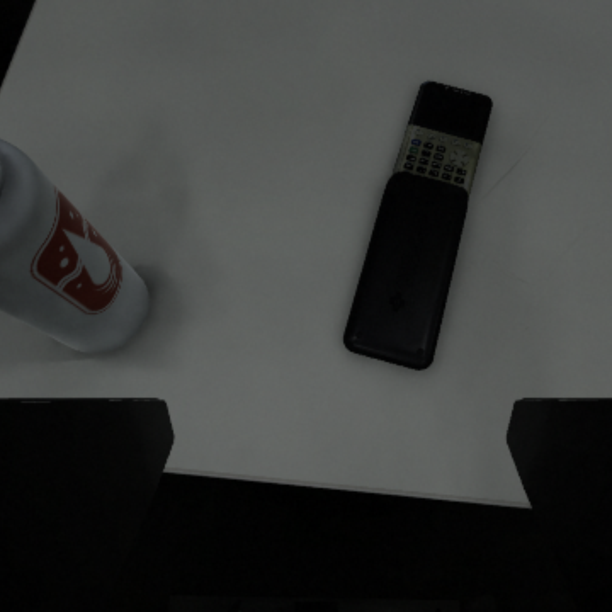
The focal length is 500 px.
The black calculator cover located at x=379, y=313, relative to the gripper: left side or right side? right
Is the white water bottle located at x=24, y=218 at a distance of less than 16 cm from the tips of the gripper fingers? Write 1 for yes and 0 for no. 0
The black calculator cover: how far in front of the fingers, along the direction the hand points? Report lengths in cm. Round it. 32
